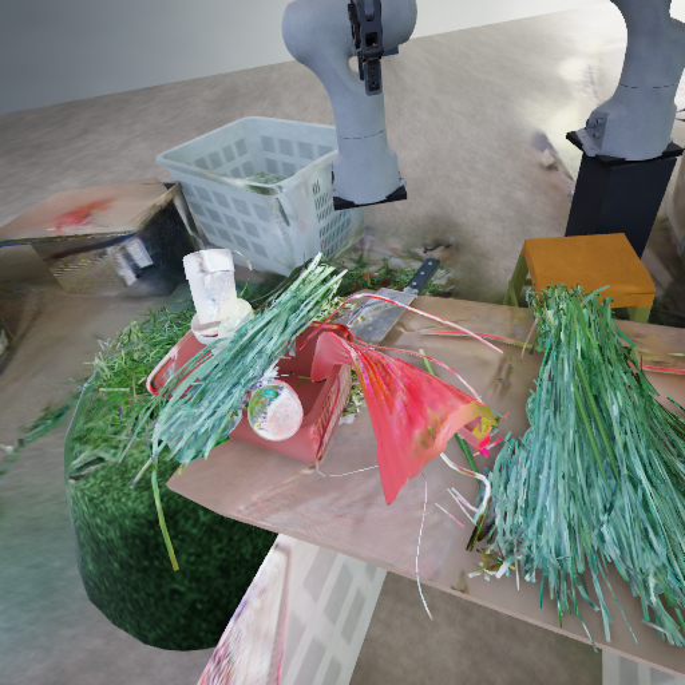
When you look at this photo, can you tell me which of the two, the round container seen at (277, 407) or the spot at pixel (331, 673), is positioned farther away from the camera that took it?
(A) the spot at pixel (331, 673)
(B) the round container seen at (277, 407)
A
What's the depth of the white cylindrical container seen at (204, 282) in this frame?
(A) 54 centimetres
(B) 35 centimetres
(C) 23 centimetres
A
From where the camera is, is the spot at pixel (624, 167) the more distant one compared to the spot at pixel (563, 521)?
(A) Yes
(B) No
A
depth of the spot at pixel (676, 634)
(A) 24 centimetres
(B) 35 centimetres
B
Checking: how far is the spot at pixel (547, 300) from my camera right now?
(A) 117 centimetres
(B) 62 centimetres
B
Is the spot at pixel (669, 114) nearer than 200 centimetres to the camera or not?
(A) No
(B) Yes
B
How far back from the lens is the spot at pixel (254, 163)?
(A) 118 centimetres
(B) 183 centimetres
B
